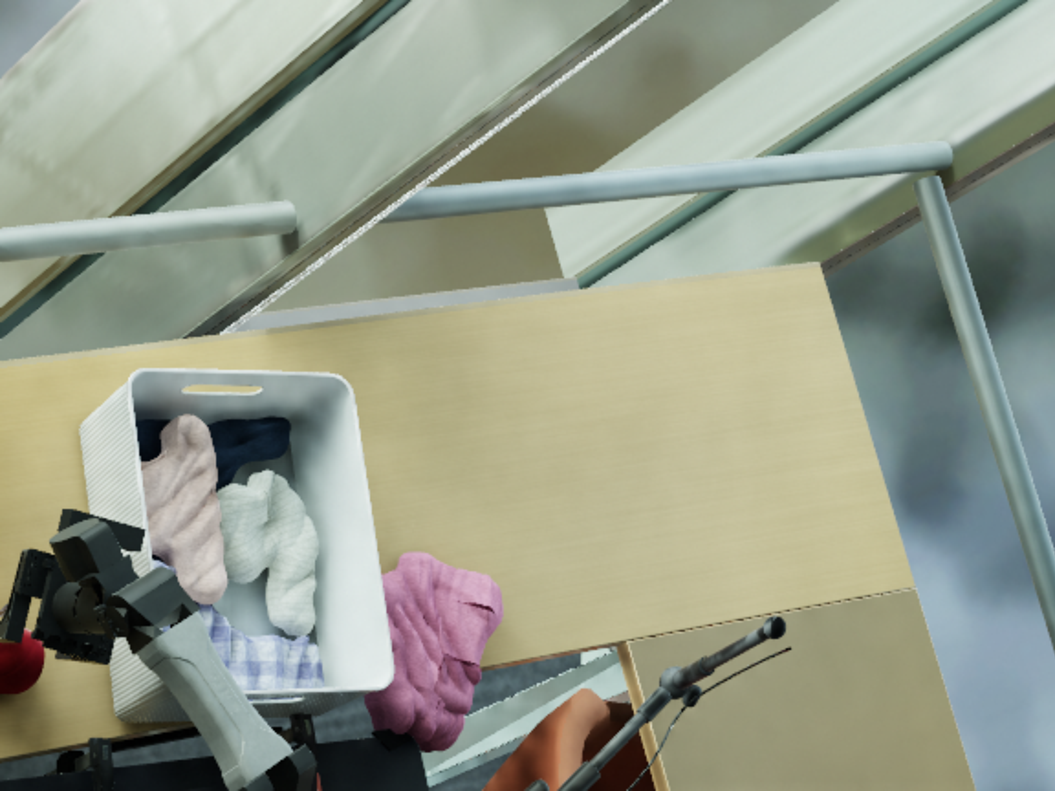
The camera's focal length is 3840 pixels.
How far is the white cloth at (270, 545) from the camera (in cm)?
449.6
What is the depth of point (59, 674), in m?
4.328
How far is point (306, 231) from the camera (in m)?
4.464
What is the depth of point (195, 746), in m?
5.242
